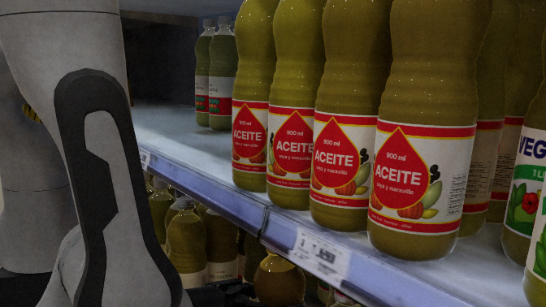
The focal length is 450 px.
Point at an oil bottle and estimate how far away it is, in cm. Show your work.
Location: (433, 91)
Endpoints: (378, 108), (476, 120)
Span in pixels = √((476 − 378)² + (120 − 108)²) = 99 px
True span ≈ 7.5 cm
Distance from the camera = focal length × true span / span in pixels = 450 × 7.5 / 99 = 34.1 cm
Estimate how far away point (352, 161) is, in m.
0.412
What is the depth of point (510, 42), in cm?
38.8
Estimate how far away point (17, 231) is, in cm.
75.5
